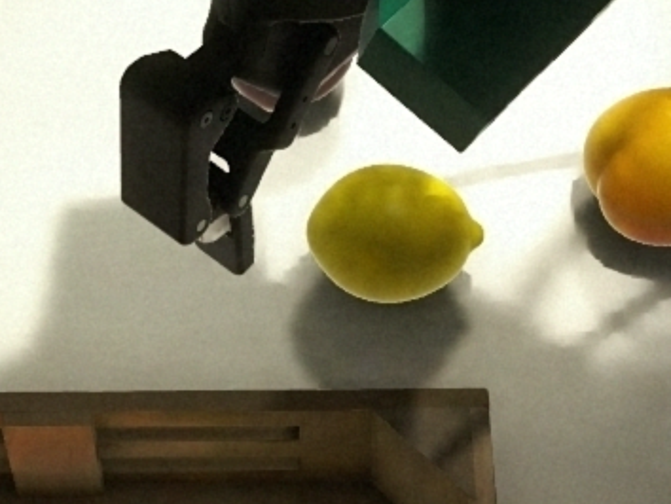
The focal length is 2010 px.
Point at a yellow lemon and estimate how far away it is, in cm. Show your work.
Position in the image: (421, 232)
Endpoints: (338, 180), (444, 285)
Apparent size = √((444 - 338)² + (285 - 180)²) = 149 px
Physical size ≈ 5.5 cm
Depth = focal length × physical size / apparent size = 2010 × 5.5 / 149 = 74.2 cm
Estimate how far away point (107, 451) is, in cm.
69.8
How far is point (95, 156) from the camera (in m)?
0.813
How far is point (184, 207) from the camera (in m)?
0.587
